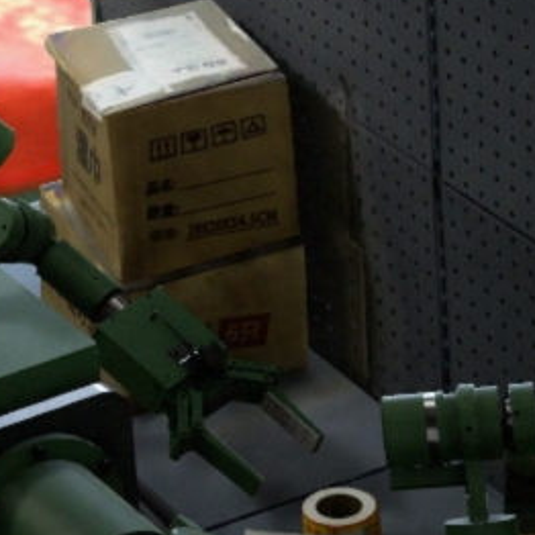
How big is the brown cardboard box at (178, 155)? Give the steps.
Real span ≈ 26.6 cm
Edges: (146, 12), (202, 261)
Span in the image = √((202 − 146)² + (261 − 12)²) = 255 px
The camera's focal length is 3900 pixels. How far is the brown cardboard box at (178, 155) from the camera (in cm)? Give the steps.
Depth = focal length × real span ÷ span in the image = 3900 × 26.6 ÷ 255 = 406.8 cm
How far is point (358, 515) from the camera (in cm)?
355.6
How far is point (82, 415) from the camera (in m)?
2.98
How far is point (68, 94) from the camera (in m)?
3.87
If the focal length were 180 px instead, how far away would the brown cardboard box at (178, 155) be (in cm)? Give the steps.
Depth = focal length × real span ÷ span in the image = 180 × 26.6 ÷ 255 = 18.8 cm
